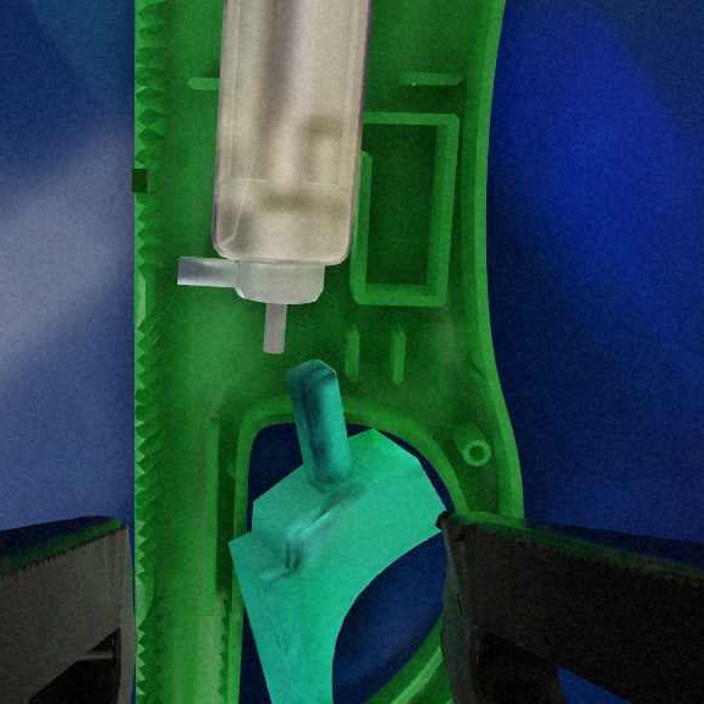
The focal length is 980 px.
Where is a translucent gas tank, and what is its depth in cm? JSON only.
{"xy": [285, 137], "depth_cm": 9.5}
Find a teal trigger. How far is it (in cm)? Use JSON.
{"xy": [302, 609], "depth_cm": 10.3}
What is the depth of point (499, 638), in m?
0.08
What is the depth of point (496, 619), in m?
0.07
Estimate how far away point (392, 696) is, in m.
0.11
